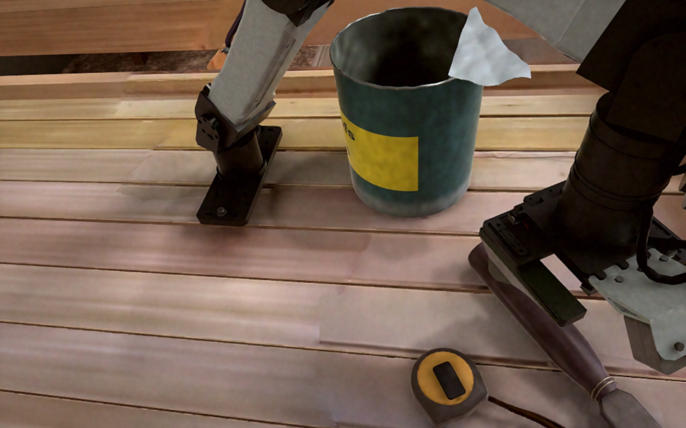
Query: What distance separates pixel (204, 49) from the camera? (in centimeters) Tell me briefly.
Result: Pixel (204, 49) appears at a camera distance of 125.3 cm.
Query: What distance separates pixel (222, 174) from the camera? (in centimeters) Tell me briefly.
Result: Pixel (222, 174) appears at a camera distance of 63.7 cm.
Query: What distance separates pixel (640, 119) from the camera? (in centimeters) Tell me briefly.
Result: Pixel (640, 119) appears at a camera distance of 24.5 cm.
